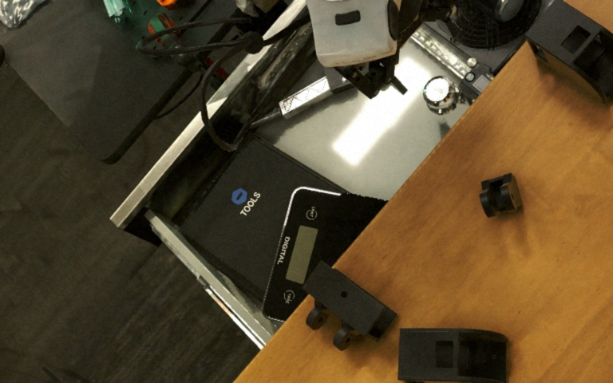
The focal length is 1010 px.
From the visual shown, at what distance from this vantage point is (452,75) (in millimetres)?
1118

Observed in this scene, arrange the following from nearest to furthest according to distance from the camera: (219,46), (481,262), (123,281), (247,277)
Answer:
(219,46), (481,262), (247,277), (123,281)

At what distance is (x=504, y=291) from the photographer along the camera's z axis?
86.7 cm

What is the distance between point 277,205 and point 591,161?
14.98 inches

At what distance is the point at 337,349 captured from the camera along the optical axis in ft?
2.997

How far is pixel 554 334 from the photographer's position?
33.01 inches

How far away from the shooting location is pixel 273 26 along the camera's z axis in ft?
3.761

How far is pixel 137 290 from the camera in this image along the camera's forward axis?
2165 mm

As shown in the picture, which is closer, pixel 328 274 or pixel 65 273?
pixel 328 274

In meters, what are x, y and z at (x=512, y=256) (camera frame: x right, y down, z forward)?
(0.178, 0.056, 0.873)

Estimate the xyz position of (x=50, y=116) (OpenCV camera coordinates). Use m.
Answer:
(-0.615, -0.179, 2.419)

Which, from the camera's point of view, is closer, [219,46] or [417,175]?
[219,46]

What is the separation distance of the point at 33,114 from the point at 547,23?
1798 millimetres

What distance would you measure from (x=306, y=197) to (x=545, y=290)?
1.079ft

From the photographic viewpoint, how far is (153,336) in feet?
6.935

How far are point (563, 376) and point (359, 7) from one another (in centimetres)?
34.3

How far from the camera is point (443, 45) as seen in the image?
3.722 ft
